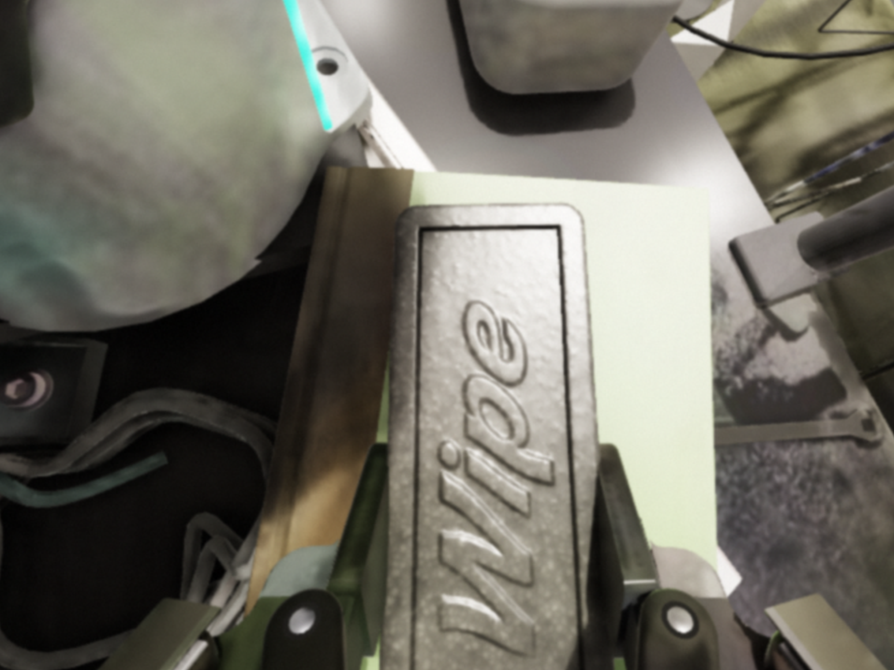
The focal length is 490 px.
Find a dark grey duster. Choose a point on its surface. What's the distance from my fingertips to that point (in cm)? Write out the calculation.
Where the fingertips would meet: pixel (494, 462), depth ≈ 12.8 cm
Dark grey duster: pixel (486, 657), depth ≈ 10.5 cm
Ahead = object depth - fingertip depth = 10.5 - 12.8 = -2.3 cm
Right of the fingertips ≈ -0.1 cm
Down from the fingertips ≈ 3.2 cm
Distance = √(ahead² + right² + down²) = √((-2.3)² + (-0.1)² + 3.2²) = 3.9 cm
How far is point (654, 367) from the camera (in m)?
0.164
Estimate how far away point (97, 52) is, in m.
0.098
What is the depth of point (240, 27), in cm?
12.6
